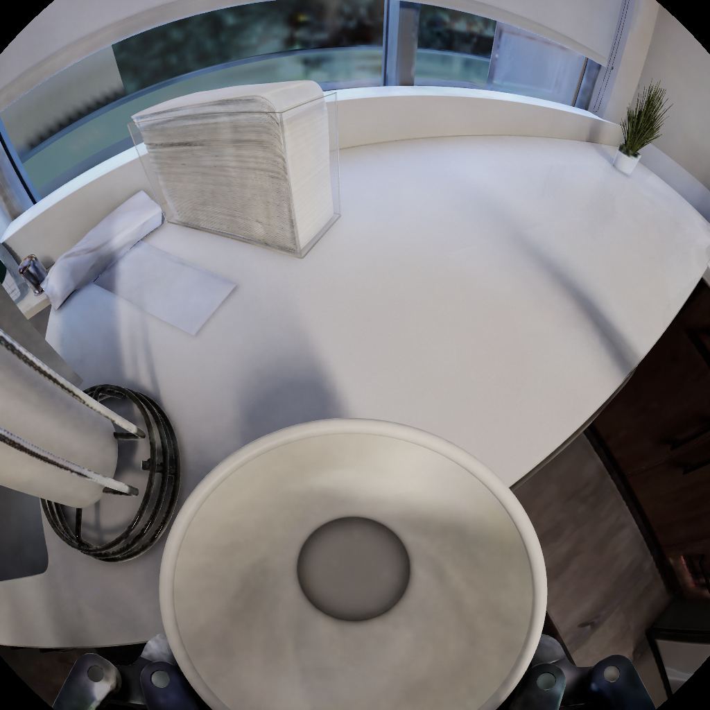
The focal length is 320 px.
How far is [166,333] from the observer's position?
29.9 cm

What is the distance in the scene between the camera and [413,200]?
0.423m

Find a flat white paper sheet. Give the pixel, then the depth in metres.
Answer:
(189, 291), 0.327 metres

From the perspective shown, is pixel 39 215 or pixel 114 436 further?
pixel 39 215

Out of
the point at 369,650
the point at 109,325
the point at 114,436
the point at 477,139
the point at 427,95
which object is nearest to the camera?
the point at 369,650

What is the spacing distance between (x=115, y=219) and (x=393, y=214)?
0.423 m

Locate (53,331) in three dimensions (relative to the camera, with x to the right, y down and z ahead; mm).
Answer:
(-419, -32, 304)

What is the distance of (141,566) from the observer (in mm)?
180

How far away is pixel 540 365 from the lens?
28.0cm

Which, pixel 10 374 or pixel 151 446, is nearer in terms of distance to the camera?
pixel 10 374

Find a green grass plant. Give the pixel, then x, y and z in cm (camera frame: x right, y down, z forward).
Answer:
(641, 132), at (83.7, -65.1, 49.7)

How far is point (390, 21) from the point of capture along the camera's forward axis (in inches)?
16.14

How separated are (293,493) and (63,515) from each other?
299 millimetres

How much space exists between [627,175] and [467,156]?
0.661 m

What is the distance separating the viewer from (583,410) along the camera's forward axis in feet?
0.832

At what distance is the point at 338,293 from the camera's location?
324mm

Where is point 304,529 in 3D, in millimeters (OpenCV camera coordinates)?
(-24, 82, 134)

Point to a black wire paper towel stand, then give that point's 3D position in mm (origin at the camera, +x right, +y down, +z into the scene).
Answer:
[138,401], at (-181, 39, 224)

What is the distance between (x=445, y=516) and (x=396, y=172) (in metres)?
0.521

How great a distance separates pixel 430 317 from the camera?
1.012ft
